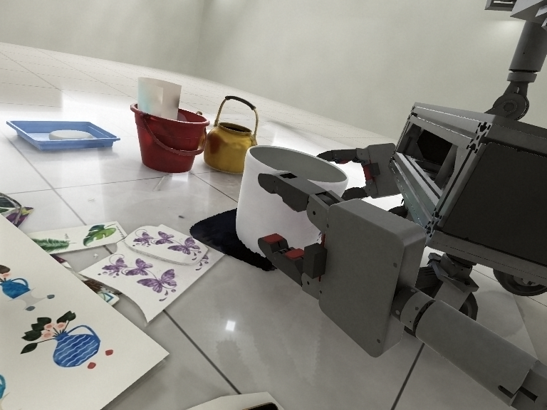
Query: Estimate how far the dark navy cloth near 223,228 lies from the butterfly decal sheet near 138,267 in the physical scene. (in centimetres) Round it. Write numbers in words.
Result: Twenty-four centimetres.
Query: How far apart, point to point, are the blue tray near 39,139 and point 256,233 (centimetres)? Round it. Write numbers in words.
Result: Eighty-three centimetres.
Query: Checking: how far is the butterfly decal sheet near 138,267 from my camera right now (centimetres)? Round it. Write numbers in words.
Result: Fifty-six centimetres.
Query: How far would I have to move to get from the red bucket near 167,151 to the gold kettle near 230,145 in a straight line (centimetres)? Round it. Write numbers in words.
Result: Twenty-three centimetres.
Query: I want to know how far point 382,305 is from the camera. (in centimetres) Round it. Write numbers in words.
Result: Thirty-five centimetres.
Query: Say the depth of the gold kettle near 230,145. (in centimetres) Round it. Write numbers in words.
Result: One hundred ten centimetres.
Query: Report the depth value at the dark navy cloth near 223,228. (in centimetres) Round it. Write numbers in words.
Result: Seventy-six centimetres.
